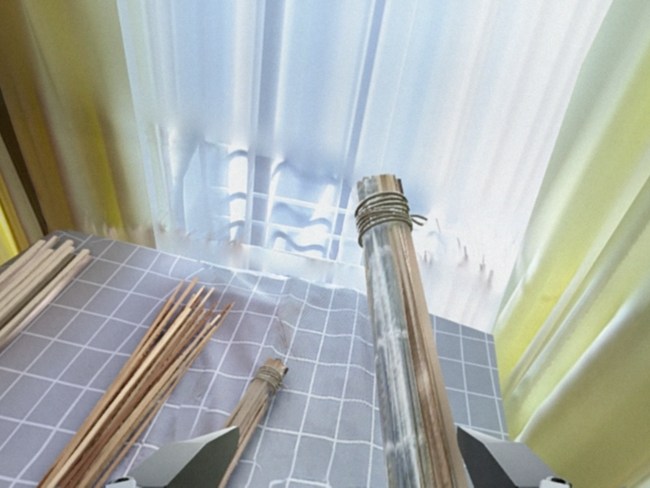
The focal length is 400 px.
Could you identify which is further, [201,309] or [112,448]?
[201,309]

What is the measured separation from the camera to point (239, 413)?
0.448 metres

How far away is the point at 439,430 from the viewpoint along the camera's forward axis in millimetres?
174

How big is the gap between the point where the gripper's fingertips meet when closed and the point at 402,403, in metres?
0.035

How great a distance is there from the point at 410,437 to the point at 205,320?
0.425 meters

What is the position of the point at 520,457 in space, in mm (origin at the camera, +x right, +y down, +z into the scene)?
(53, 58, 105)

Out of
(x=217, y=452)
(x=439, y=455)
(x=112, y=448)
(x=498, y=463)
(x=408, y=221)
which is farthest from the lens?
(x=112, y=448)

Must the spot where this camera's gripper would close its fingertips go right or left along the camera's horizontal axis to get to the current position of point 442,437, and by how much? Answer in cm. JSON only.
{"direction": "right", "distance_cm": 4.2}

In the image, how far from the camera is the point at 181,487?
0.343ft

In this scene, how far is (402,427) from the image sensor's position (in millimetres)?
176

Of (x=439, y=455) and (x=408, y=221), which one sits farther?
(x=408, y=221)

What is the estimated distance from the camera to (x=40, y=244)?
0.643m

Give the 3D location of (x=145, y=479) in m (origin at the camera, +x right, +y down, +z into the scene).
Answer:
(-0.042, 0.056, 0.100)

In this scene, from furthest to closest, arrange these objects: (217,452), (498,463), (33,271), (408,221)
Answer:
(33,271) → (408,221) → (217,452) → (498,463)

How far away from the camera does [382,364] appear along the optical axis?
0.191 m

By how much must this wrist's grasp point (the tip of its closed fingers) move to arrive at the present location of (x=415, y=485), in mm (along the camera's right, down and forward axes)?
(29, 30, 9)

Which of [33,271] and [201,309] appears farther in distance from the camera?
[33,271]

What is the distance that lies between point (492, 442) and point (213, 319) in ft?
1.633

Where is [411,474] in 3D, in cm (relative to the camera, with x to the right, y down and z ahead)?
(3.7, 9.8, 16.7)

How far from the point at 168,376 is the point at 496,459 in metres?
0.453

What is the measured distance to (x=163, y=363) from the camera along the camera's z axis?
49.4 cm

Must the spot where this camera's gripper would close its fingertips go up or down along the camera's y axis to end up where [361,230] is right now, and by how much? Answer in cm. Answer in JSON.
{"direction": "up", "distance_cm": 7.8}

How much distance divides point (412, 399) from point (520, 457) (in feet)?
0.263

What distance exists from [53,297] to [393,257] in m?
0.543

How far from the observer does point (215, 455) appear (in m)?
0.129

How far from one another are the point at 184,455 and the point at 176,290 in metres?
0.507

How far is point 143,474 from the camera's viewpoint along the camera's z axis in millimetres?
103
